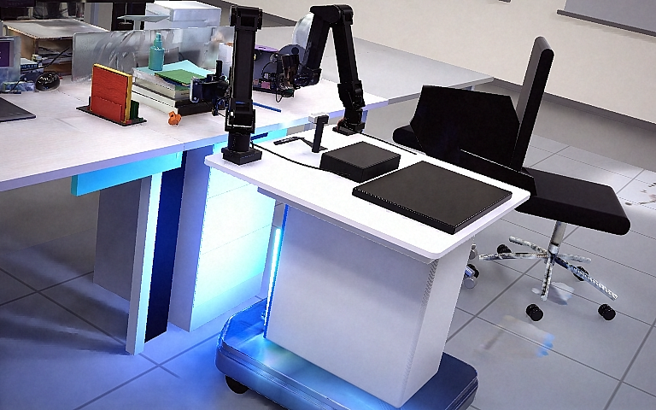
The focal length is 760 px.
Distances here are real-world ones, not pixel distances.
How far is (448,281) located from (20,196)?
2144mm

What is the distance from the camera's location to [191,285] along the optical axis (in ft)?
8.398

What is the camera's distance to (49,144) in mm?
1941

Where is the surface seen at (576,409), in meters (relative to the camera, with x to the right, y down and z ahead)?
(0.857, 0.704, 2.607)

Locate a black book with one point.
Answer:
[147, 91]

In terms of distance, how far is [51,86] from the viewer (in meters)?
2.368

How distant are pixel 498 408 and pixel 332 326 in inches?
27.96

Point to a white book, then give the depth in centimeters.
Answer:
(169, 93), 237.6 centimeters

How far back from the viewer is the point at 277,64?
272.4cm

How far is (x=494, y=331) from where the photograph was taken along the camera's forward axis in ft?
9.898

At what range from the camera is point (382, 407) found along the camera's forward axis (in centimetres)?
216.4

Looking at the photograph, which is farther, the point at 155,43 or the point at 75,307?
the point at 75,307

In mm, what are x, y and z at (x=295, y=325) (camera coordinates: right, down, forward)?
(-100, 367, 2301)

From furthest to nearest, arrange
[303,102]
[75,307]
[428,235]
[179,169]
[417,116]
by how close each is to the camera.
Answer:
1. [417,116]
2. [303,102]
3. [75,307]
4. [179,169]
5. [428,235]

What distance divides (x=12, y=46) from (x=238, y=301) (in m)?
1.183

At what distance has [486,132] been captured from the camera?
2999 millimetres

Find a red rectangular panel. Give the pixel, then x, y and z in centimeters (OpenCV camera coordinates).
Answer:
[117,88], at (-60.3, -33.4, 217.2)

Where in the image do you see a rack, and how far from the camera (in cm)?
(99, 105), 221.3 cm

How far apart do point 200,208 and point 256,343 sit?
0.473 metres

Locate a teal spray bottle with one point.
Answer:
(155, 56)

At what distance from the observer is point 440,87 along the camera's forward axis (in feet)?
9.821

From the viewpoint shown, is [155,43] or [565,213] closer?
[155,43]
